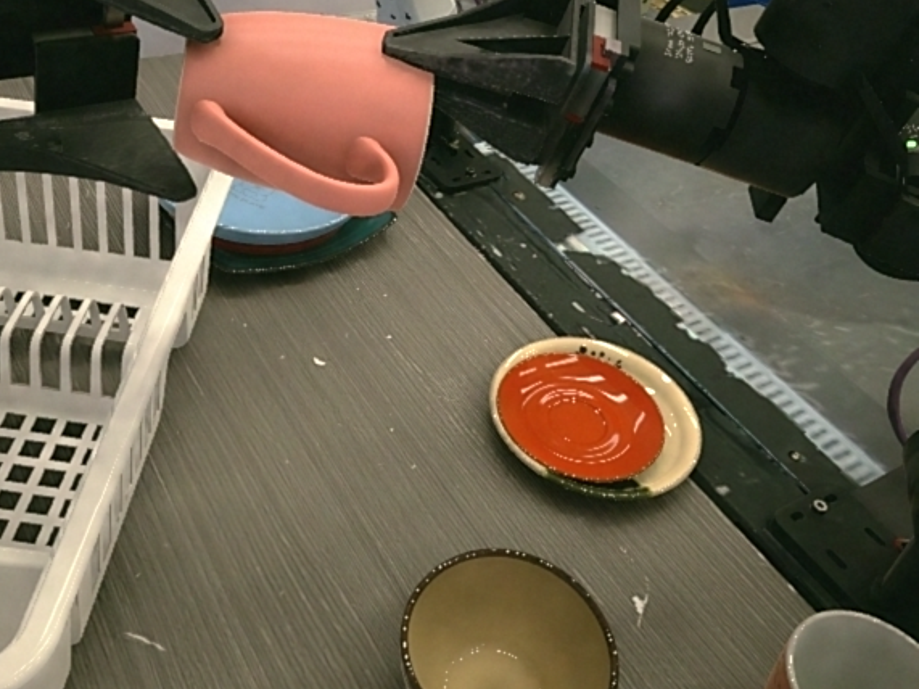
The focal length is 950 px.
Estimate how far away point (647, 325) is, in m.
0.789
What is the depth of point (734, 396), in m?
0.732
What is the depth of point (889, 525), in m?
0.646
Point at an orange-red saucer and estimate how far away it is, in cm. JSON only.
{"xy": [593, 401], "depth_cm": 70.1}
